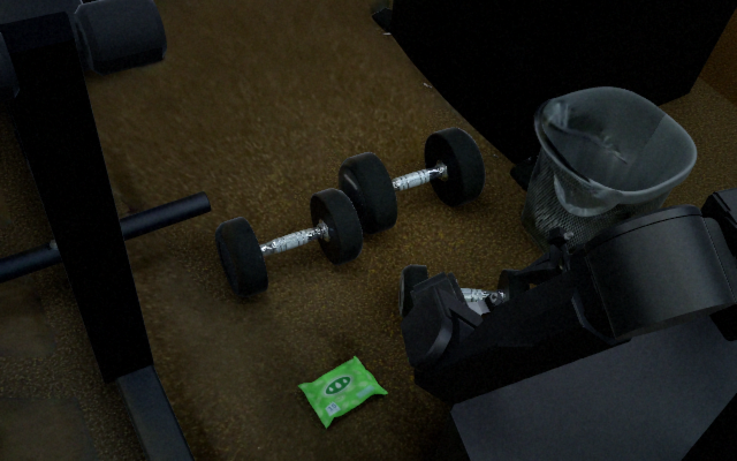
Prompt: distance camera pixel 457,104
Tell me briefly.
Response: Approximately 2.05 metres.

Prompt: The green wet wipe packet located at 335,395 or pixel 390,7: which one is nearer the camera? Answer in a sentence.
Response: The green wet wipe packet located at 335,395 is closest.

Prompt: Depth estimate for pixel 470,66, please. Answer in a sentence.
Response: I'd say 1.94 metres.

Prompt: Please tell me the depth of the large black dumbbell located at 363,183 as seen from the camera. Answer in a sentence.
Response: Its depth is about 1.69 metres.

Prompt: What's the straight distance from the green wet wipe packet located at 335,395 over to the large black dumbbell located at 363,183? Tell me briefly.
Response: Looks like 0.43 metres.

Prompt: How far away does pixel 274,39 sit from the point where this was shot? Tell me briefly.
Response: Approximately 2.20 metres.

